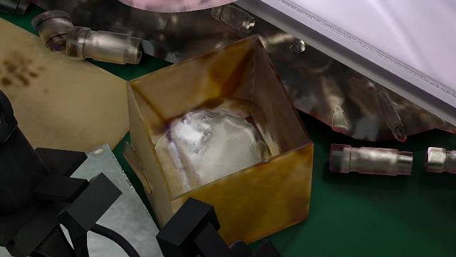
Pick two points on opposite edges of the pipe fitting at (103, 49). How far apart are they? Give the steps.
Actual size ~ 3.5 cm
Edges: (102, 61), (106, 31)
Apparent size = sqrt((106 - 102)**2 + (61 - 31)**2) = 30 px
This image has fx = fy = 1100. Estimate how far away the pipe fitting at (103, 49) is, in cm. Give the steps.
Depth = focal length * actual size / apparent size = 1100 * 3.5 / 30 = 128.3 cm
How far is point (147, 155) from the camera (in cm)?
106.4
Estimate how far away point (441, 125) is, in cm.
120.8
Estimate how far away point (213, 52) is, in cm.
109.4
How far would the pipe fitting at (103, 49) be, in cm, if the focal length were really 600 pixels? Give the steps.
Depth = focal length * actual size / apparent size = 600 * 3.5 / 30 = 70.0 cm
